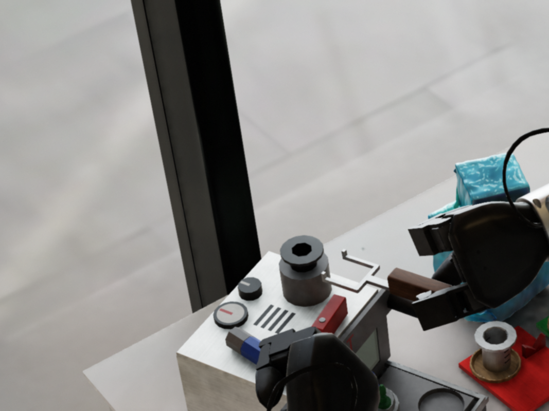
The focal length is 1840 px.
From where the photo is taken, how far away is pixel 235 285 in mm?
1942

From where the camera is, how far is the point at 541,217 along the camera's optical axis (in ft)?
5.07

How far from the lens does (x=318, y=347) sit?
56.79 inches

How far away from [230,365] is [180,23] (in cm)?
32.4

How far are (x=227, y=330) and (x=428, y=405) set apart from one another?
0.20 meters

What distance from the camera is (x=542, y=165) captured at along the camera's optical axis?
200.8 centimetres

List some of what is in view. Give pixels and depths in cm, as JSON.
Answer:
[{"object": "dark grey flanged cylinder", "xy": [301, 253], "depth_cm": 170.7}, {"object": "red station", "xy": [537, 364], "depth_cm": 177.1}, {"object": "beaker", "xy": [496, 338], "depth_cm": 177.2}, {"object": "lifter", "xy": [397, 277], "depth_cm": 163.0}]

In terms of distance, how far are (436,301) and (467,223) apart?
0.07 metres

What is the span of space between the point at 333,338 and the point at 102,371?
0.45 meters

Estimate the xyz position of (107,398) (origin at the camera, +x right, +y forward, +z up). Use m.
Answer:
(-0.164, 1.810, -0.190)

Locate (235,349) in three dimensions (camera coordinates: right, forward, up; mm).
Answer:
(-35, 1663, -131)

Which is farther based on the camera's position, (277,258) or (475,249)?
(277,258)

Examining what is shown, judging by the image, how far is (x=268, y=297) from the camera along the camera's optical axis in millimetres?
1723

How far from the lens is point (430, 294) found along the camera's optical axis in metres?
1.57

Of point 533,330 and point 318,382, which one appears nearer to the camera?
point 318,382

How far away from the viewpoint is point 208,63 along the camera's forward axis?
5.790 ft

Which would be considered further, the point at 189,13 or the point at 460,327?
the point at 460,327

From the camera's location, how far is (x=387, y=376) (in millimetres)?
1744
